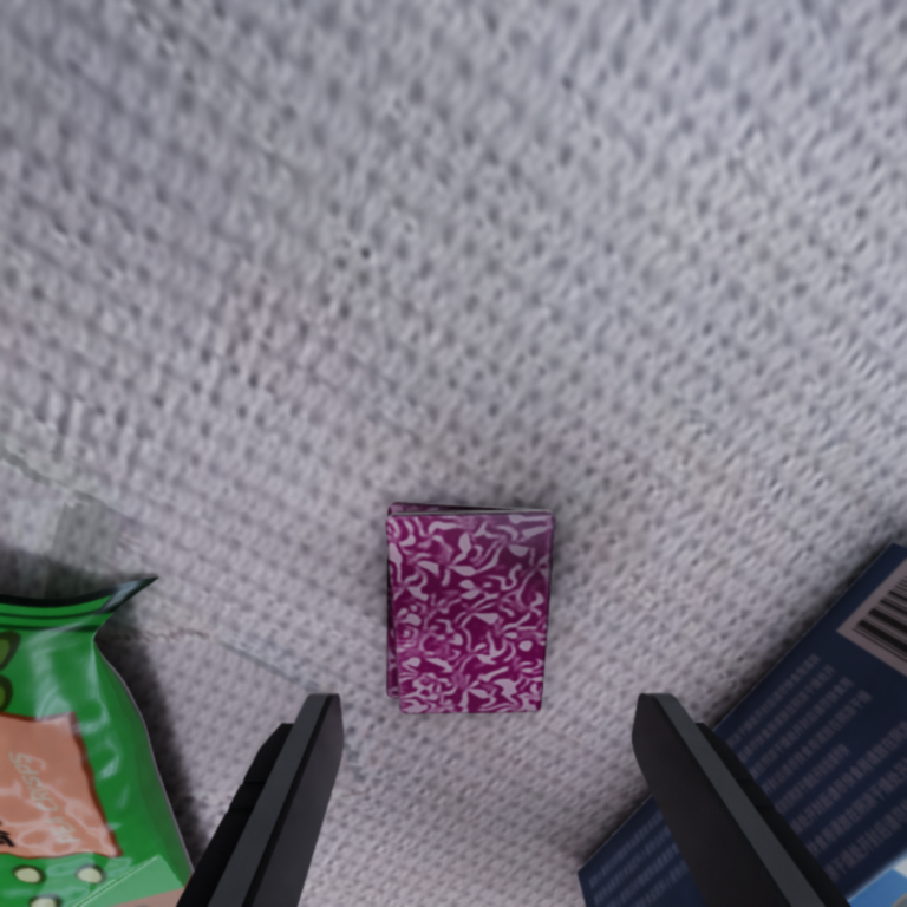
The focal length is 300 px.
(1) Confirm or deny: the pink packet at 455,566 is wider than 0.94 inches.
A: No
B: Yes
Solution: B: Yes
